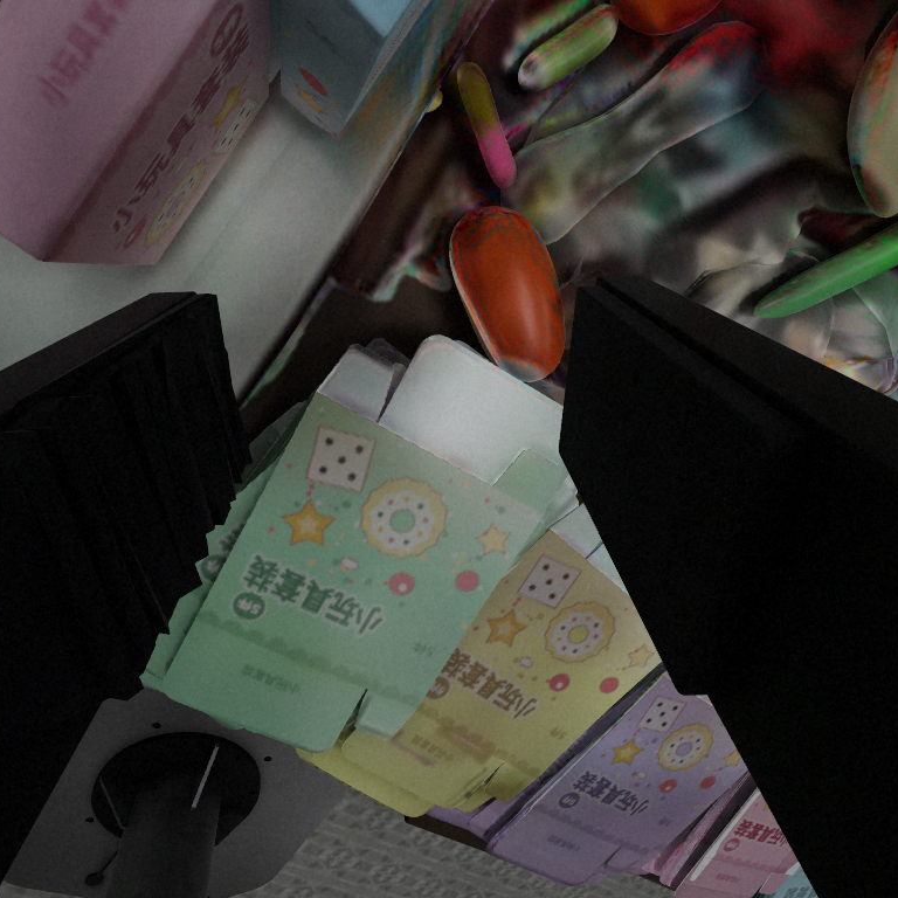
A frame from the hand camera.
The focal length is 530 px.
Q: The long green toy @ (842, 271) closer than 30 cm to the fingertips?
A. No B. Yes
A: B
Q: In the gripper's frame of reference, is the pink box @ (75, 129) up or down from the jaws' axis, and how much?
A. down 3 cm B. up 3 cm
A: B
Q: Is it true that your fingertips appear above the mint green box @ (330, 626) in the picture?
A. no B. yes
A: B
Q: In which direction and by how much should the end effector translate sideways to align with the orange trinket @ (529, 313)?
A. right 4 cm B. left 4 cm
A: A
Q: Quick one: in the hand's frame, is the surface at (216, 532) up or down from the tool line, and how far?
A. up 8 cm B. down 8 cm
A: B
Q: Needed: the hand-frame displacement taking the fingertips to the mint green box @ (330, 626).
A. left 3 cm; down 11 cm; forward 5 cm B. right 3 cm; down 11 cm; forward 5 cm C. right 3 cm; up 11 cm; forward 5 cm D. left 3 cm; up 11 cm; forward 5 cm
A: A
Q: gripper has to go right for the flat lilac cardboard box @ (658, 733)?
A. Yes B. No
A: A
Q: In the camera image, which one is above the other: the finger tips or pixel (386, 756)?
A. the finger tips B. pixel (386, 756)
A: A
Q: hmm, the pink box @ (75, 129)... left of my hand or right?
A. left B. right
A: A
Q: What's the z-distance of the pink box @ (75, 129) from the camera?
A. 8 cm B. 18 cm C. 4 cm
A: A
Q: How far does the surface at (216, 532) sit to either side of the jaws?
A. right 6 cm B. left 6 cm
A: B
